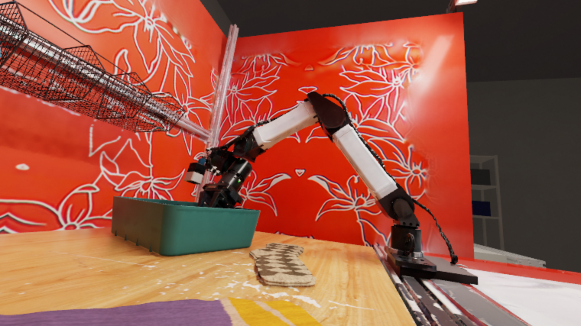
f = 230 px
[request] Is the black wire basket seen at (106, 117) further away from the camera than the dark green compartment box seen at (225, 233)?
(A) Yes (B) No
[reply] A
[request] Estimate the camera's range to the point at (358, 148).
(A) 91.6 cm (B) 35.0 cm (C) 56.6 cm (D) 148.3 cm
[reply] C
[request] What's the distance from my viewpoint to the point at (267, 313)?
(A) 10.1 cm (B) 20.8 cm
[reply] B
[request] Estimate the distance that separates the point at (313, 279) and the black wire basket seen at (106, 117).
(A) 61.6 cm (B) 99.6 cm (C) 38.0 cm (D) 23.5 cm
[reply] A
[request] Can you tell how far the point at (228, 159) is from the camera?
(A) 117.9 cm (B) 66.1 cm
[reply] B
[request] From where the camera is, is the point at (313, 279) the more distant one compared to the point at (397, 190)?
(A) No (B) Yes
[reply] A
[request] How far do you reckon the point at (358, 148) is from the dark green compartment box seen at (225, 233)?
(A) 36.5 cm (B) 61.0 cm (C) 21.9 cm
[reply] A
